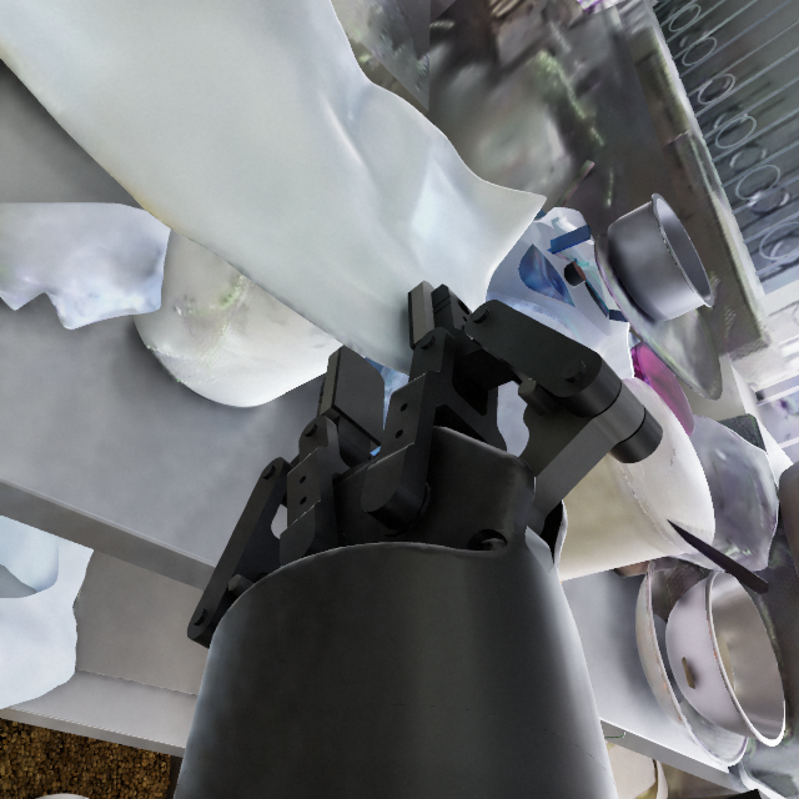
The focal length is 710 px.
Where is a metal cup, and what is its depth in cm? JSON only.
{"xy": [641, 252], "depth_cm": 40.3}
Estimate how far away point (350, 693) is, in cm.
10.0
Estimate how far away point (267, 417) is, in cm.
47.4
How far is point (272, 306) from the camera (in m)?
0.367
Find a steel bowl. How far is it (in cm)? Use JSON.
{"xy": [747, 638], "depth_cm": 79.2}
